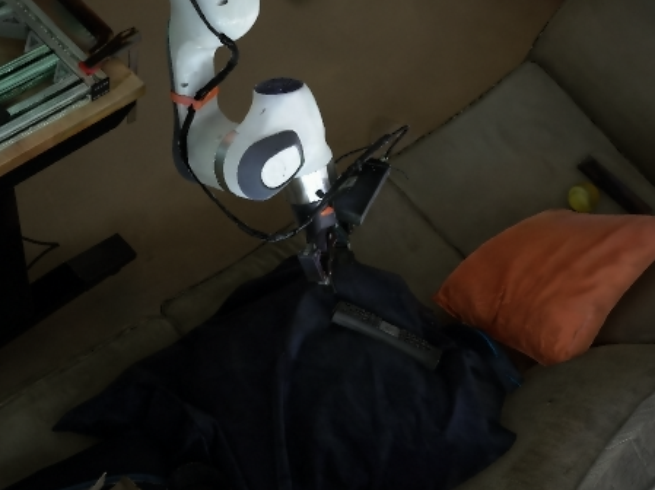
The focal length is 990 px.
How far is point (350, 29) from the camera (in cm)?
285.2
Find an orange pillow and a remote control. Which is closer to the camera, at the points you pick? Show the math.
Orange pillow: pixel (522, 282), depth ≈ 177.7 cm
Remote control: pixel (361, 324), depth ≈ 158.5 cm
Compare the depths: 158.5 < 177.7
Closer to the camera: remote control
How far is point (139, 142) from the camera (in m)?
2.479
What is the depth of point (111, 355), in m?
1.726
